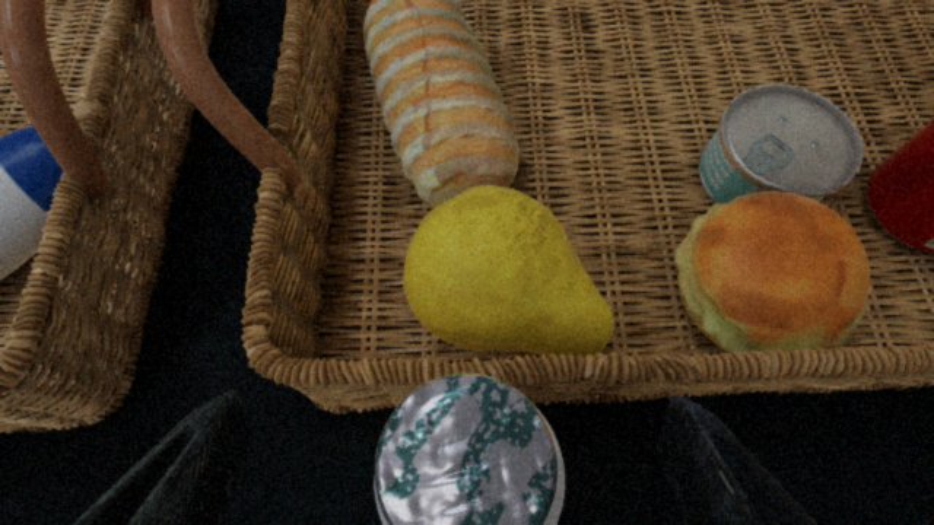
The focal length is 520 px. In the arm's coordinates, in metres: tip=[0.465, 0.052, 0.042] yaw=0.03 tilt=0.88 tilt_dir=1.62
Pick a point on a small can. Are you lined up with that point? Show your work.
Small can: pixel (775, 117)
Spot straight below the gripper: (467, 462)
Offset right in the image ~ 0.143 m
Offset up in the image ~ 0.148 m
Image right, in the arm's axes = (cos(yaw), sin(yaw)) = (cos(0.03), sin(0.03)) = (1.000, 0.030)
Image up, in the arm's axes = (-sin(yaw), cos(yaw)) = (-0.030, 1.000)
Move = offset right * image right + offset up * image up = 0.143 * (1.000, 0.030) + 0.148 * (-0.030, 1.000) = (0.139, 0.152) m
New position = tip + move = (0.465, 0.052) + (0.139, 0.152) = (0.604, 0.204) m
Length of the move = sqrt(0.139**2 + 0.152**2) = 0.206 m
Lined up (within 0.02 m)? 0.206 >= 0.02, so no
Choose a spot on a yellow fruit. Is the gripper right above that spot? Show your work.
Yellow fruit: pixel (510, 288)
Spot straight below the gripper: (467, 462)
Offset right in the image ~ 0.016 m
Offset up in the image ~ 0.052 m
Image right, in the arm's axes = (cos(yaw), sin(yaw)) = (cos(0.03), sin(0.03)) = (1.000, 0.030)
Image up, in the arm's axes = (-sin(yaw), cos(yaw)) = (-0.030, 1.000)
Move = offset right * image right + offset up * image up = 0.016 * (1.000, 0.030) + 0.052 * (-0.030, 1.000) = (0.014, 0.052) m
New position = tip + move = (0.465, 0.052) + (0.014, 0.052) = (0.479, 0.104) m
Length of the move = sqrt(0.014**2 + 0.052**2) = 0.054 m
Lined up (within 0.02 m)? 0.054 >= 0.02, so no
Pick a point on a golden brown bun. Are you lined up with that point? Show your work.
Golden brown bun: pixel (771, 248)
Spot straight below the gripper: (467, 462)
Offset right in the image ~ 0.114 m
Offset up in the image ~ 0.072 m
Image right, in the arm's axes = (cos(yaw), sin(yaw)) = (cos(0.03), sin(0.03)) = (1.000, 0.030)
Image up, in the arm's axes = (-sin(yaw), cos(yaw)) = (-0.030, 1.000)
Move = offset right * image right + offset up * image up = 0.114 * (1.000, 0.030) + 0.072 * (-0.030, 1.000) = (0.112, 0.075) m
New position = tip + move = (0.465, 0.052) + (0.112, 0.075) = (0.577, 0.127) m
Length of the move = sqrt(0.112**2 + 0.075**2) = 0.135 m
Lined up (within 0.02 m)? 0.135 >= 0.02, so no
